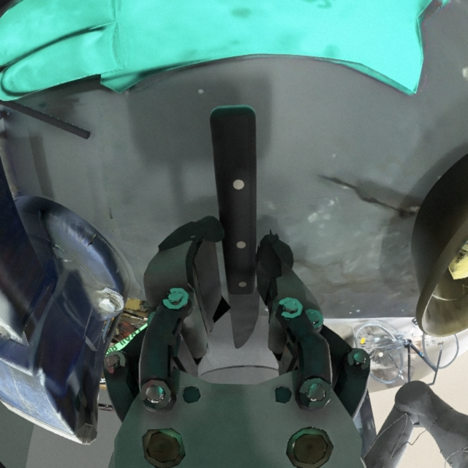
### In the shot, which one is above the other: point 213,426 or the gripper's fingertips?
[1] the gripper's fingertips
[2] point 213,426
[1]

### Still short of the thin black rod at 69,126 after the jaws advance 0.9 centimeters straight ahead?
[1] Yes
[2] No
[1]

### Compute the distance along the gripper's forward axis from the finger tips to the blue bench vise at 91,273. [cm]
0.8 centimeters

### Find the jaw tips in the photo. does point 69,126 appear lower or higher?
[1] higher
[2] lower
[1]

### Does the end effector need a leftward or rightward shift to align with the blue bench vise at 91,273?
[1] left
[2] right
[1]

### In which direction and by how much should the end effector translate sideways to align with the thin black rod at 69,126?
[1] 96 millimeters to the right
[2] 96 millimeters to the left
[2]

